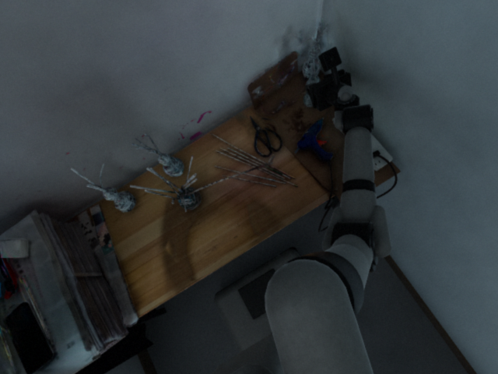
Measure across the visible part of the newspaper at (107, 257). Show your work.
Real size ~ 38.6 cm
Endpoints: (83, 212), (138, 316)
Apparent size = sqrt((138 - 83)**2 + (316 - 212)**2) = 118 px
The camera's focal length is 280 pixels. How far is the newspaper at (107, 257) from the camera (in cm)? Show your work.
Depth = focal length * real size / apparent size = 280 * 38.6 / 118 = 91.6 cm
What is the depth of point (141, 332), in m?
1.42
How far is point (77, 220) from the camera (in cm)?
92.6
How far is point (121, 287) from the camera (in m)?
0.84
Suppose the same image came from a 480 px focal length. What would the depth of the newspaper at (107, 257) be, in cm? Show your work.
Depth = focal length * real size / apparent size = 480 * 38.6 / 118 = 157.0 cm
